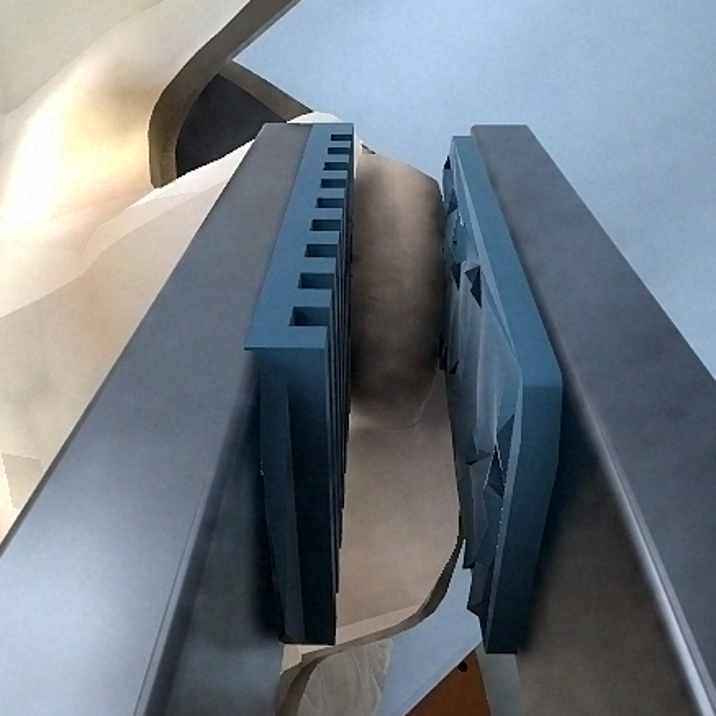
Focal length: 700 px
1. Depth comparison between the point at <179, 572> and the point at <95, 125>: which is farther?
The point at <95, 125> sits farther back.
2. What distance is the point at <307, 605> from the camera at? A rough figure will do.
That's 5cm.
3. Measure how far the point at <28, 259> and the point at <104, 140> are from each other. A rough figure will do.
About 3cm apart.
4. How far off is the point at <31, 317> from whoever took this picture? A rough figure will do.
I'd estimate 11cm.
